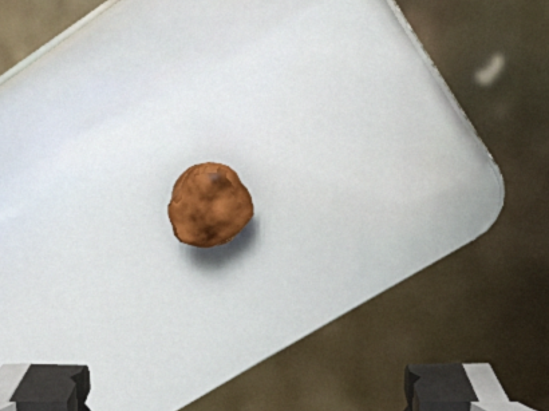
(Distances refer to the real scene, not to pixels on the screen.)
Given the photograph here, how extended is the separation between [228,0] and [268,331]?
0.357 feet

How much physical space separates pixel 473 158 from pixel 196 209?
8.5 cm

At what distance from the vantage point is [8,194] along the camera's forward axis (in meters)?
0.28

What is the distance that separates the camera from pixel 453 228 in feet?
0.94

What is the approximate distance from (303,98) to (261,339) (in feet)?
0.27

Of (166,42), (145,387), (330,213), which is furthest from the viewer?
(145,387)

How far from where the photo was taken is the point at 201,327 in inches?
11.88

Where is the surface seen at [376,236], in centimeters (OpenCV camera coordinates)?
(3.2, 1.0, 28.8)

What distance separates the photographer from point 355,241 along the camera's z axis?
289 millimetres

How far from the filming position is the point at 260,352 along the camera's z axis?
1.002 feet

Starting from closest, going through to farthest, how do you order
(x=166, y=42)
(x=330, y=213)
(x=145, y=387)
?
(x=166, y=42), (x=330, y=213), (x=145, y=387)

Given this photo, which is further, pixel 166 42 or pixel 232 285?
pixel 232 285

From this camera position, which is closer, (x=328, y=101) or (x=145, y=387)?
(x=328, y=101)

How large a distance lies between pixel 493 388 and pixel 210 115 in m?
0.14

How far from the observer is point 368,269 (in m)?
0.29

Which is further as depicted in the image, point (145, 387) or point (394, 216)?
point (145, 387)

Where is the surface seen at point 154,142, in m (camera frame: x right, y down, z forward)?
(-0.036, -0.019, 0.277)

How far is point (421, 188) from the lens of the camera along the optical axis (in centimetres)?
28.2

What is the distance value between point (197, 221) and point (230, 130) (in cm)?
2.9

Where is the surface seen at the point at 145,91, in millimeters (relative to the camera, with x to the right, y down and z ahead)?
(-38, -34, 270)

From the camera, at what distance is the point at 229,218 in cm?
27.0

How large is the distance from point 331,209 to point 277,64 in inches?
1.92

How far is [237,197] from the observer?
26.9 centimetres
